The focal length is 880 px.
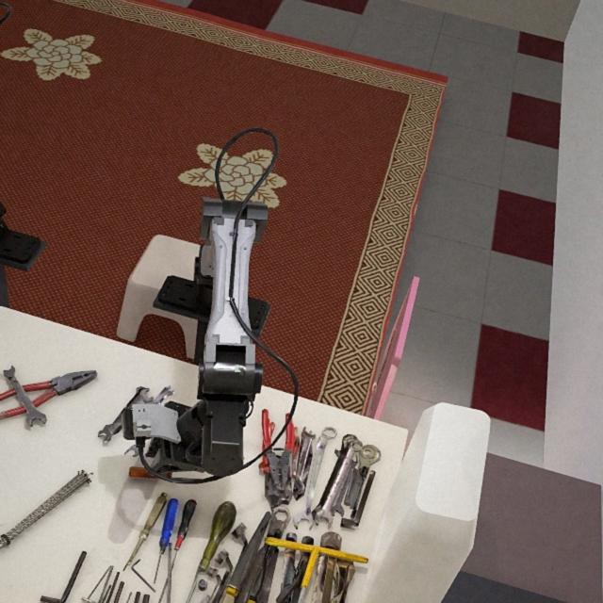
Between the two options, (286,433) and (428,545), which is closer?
(428,545)

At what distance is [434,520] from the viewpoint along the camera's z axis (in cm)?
102.0

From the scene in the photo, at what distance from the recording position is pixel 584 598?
4.436 ft

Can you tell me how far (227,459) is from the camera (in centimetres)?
117.5

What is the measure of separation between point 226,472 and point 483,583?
432mm

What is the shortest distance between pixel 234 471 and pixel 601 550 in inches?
25.21

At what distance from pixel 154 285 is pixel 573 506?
0.95 meters

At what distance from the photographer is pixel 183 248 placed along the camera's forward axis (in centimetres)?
198.4

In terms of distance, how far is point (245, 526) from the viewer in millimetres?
1329

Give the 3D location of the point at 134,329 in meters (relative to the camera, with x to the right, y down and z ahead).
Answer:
(-0.372, 0.062, 1.955)

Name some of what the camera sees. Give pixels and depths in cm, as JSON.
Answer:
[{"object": "translucent yellowish screwdriver", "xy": [154, 514], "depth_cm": 132.7}, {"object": "silver wrench", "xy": [323, 515], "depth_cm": 136.9}, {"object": "olive handled screwdriver", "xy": [220, 527], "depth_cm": 131.4}, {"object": "red wire stripper", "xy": [283, 463], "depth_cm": 141.6}]

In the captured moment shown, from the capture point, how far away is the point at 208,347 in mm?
1176

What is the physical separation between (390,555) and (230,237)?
1.555ft

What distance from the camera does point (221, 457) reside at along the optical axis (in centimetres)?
117.1

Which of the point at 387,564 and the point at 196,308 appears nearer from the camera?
the point at 387,564

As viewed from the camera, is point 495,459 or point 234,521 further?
point 495,459

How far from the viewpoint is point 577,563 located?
1.39 meters

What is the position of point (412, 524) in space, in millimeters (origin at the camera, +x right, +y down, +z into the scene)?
(129, 260, 1026)
